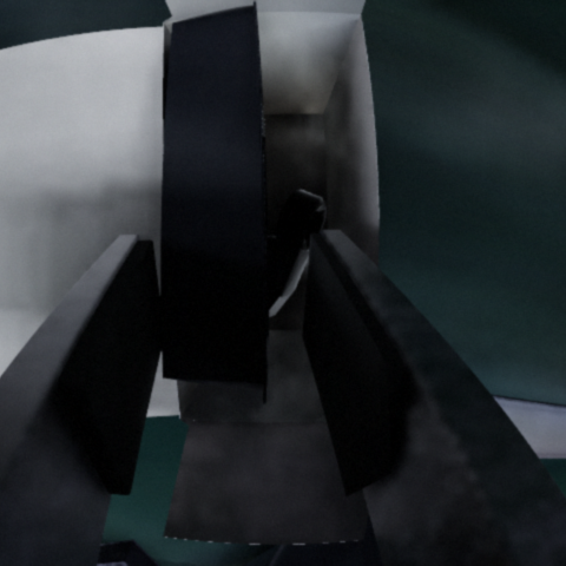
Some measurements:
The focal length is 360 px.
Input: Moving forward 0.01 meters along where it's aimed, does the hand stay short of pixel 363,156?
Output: yep
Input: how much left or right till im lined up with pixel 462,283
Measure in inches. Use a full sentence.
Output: Lining my fingers up with pixel 462,283 takes a sideways move of 4.7 inches right.
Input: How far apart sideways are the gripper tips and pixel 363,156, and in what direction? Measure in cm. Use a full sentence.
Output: Compared with the fingertips, pixel 363,156 sits off to the side by 3.4 centimeters right.
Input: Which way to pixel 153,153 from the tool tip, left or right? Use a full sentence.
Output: Relative to my fingers, pixel 153,153 is on my left.
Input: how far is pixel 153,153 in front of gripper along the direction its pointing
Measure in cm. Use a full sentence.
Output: The along-axis distance from the fingertips to pixel 153,153 works out to 1.6 centimeters.
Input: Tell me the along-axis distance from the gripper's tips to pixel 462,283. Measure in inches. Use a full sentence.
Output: The forward offset of pixel 462,283 from the gripper's fingertips along the gripper's pointing direction is 3.0 inches.
